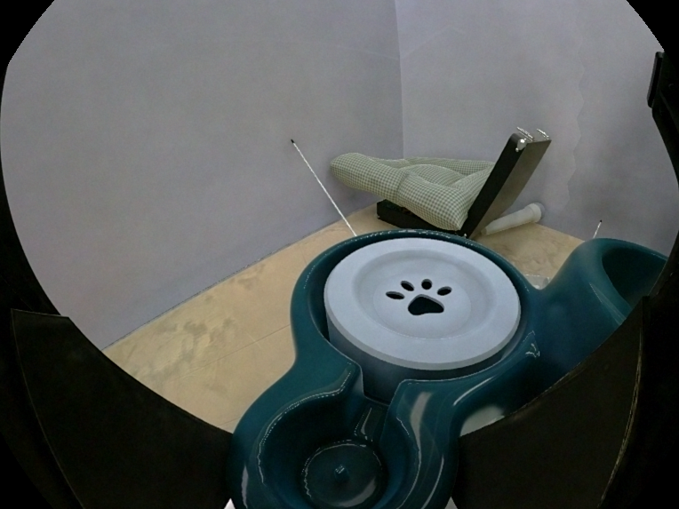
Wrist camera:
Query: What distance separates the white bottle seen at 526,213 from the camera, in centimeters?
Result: 52.1 cm
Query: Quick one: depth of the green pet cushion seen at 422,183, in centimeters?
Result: 45.1 cm
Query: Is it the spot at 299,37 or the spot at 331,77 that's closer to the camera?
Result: The spot at 299,37
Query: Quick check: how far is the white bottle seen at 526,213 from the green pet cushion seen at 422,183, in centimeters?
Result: 30.9 cm
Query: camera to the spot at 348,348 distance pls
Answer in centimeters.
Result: 9.2 cm
